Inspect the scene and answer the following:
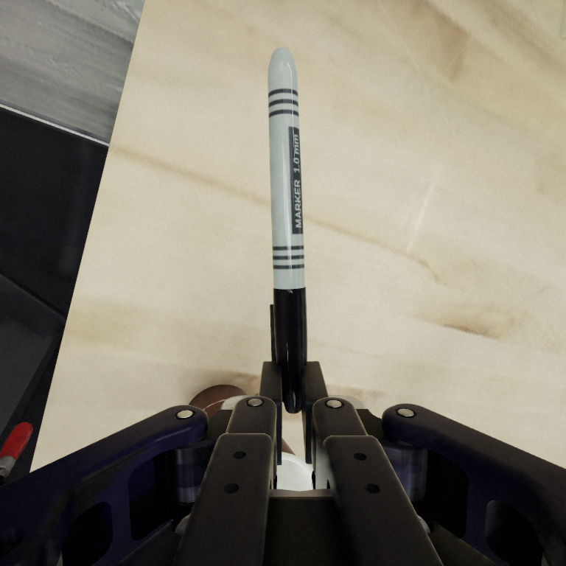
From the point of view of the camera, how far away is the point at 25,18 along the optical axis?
0.85 m

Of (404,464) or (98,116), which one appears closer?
(404,464)

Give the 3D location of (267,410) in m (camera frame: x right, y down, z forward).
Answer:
(-0.004, 0.034, 0.096)

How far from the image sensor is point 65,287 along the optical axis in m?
1.02

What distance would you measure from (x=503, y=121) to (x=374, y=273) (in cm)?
19.5

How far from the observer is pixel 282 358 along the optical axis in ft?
0.45

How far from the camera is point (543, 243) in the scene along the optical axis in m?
0.41

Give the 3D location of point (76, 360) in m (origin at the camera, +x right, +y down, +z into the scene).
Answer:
(-0.150, 0.056, 0.257)

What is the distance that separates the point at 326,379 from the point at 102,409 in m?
0.20

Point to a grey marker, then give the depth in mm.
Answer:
(284, 147), 126 mm

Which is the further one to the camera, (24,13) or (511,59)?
(24,13)

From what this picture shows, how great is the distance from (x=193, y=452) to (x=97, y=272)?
19.7 centimetres

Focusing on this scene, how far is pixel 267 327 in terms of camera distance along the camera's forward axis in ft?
1.00

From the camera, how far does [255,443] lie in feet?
0.24

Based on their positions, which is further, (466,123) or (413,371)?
(413,371)

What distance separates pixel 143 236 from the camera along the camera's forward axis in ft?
0.83

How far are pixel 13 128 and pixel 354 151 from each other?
99.3 centimetres

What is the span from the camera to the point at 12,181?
920 millimetres
